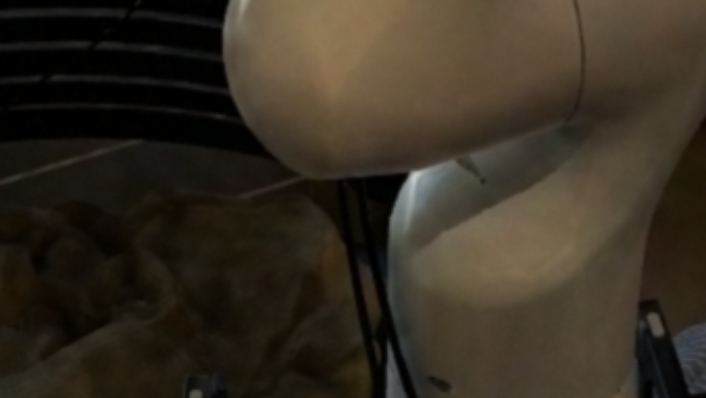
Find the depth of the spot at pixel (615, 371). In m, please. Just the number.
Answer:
1.67
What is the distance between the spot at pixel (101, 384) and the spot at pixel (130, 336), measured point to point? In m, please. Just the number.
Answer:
0.04
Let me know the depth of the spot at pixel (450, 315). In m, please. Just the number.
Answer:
1.64
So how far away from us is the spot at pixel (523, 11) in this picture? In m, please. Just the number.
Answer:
1.53
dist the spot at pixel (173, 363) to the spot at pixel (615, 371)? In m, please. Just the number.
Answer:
0.71
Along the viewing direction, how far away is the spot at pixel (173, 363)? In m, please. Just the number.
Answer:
2.34
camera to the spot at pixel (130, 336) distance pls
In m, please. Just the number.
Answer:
2.34
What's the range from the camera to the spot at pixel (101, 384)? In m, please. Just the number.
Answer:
2.31
